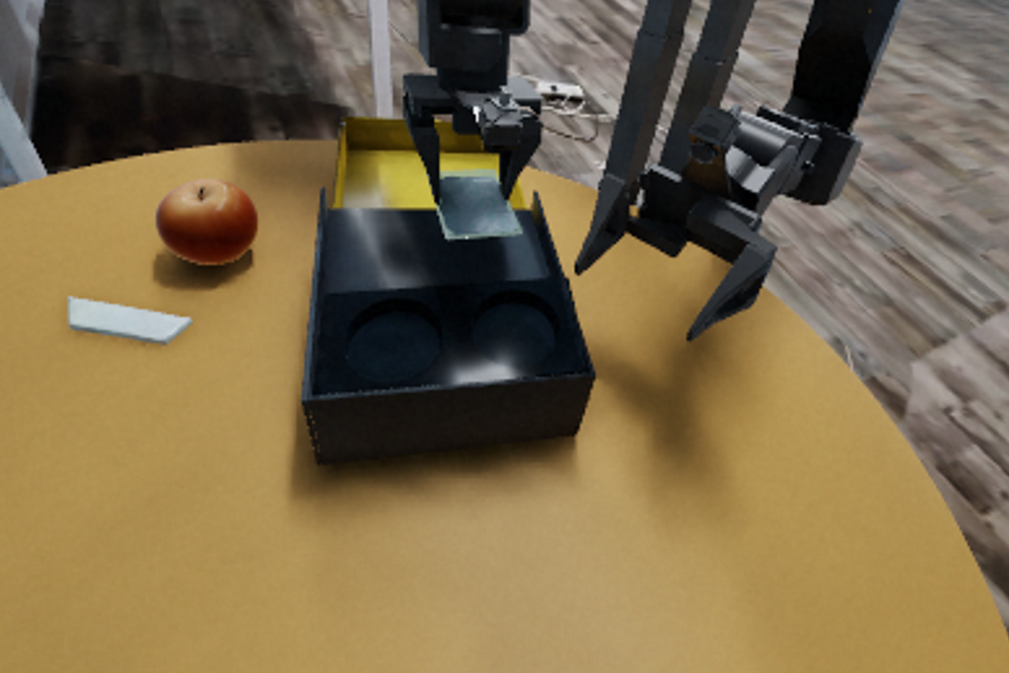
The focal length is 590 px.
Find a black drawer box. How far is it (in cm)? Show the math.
Pixel: (479, 349)
Edge pixels: (306, 326), (579, 326)
Size in the image = 579 - 306 = 273 px
Actual size: about 20.8 cm
Distance = focal length * actual size / size in the image = 590 * 20.8 / 273 = 45.0 cm
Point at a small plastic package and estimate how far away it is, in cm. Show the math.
Pixel: (492, 214)
Edge pixels: (437, 206), (509, 201)
Size in the image = sqrt((509 - 437)^2 + (206 - 201)^2) = 72 px
Actual size: about 6.5 cm
Distance = focal length * actual size / size in the image = 590 * 6.5 / 72 = 53.3 cm
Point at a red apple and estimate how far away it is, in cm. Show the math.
Pixel: (219, 219)
Edge pixels: (206, 179), (206, 265)
Size in the image = 265 - 179 = 86 px
Actual size: about 7.8 cm
Distance = focal length * actual size / size in the image = 590 * 7.8 / 86 = 53.5 cm
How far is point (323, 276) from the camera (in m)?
0.50
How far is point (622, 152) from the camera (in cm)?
101.9
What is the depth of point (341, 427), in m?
0.42
